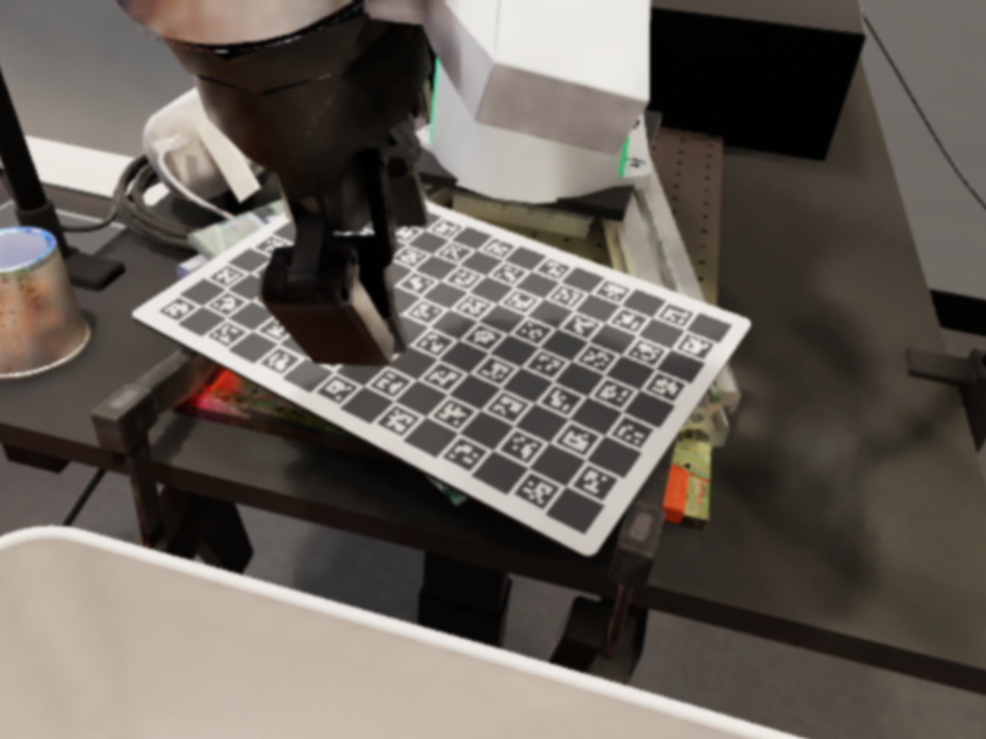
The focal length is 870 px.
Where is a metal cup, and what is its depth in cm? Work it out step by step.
Location: (30, 333)
Edge pixels: (16, 226), (27, 376)
Size in the image = √((27 − 16)² + (376 − 226)²) = 150 px
True size ≈ 9.2 cm
Distance from the camera = focal length × true size / size in the image = 870 × 9.2 / 150 = 53.4 cm
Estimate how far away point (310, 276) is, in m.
0.271
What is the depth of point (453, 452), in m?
0.419
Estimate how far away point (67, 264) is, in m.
0.617
